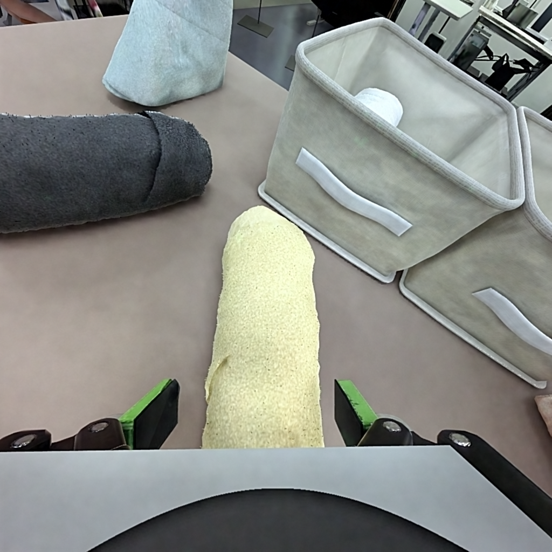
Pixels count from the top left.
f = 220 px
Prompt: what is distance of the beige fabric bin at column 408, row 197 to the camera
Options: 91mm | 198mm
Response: 198mm

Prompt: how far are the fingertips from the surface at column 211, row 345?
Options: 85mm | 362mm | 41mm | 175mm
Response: 85mm

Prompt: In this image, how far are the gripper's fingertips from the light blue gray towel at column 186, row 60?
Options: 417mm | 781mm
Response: 417mm

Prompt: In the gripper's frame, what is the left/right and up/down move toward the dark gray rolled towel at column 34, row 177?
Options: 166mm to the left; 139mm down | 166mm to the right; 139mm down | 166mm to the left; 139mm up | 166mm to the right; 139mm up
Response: 166mm to the left; 139mm up

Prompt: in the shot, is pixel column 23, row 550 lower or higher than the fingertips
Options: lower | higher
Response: lower

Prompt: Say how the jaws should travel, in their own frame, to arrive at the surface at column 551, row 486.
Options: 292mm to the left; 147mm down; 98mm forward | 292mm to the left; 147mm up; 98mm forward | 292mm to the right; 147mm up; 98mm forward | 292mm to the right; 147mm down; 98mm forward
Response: 292mm to the right; 147mm down; 98mm forward

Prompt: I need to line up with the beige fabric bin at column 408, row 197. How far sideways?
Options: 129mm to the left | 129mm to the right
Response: 129mm to the right

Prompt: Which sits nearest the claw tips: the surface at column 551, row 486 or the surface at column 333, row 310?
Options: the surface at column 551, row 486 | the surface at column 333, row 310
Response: the surface at column 333, row 310

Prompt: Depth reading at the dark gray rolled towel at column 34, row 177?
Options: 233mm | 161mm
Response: 161mm

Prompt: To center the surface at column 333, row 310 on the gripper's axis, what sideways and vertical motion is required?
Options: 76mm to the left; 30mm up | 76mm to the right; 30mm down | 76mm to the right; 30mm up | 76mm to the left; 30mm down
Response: 76mm to the right; 30mm up

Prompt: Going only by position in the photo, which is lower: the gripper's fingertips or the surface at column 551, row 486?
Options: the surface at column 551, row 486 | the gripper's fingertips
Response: the surface at column 551, row 486

